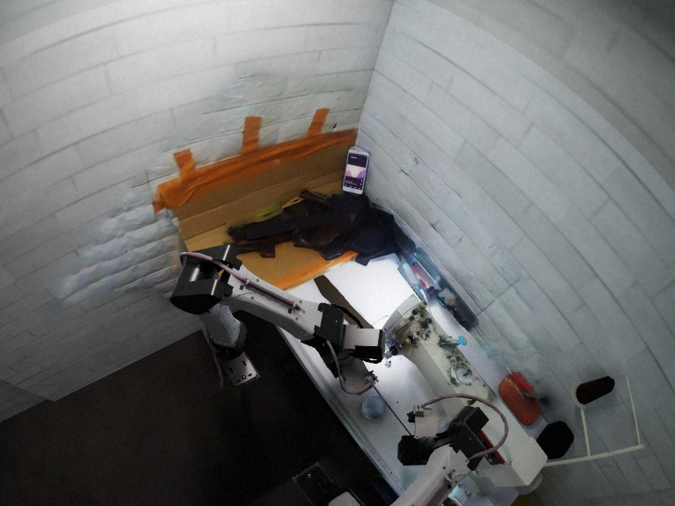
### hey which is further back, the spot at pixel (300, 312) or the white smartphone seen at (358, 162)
the white smartphone seen at (358, 162)

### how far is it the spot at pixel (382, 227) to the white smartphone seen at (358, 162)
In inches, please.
10.3 inches

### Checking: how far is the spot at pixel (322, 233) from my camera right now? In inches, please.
42.6 inches

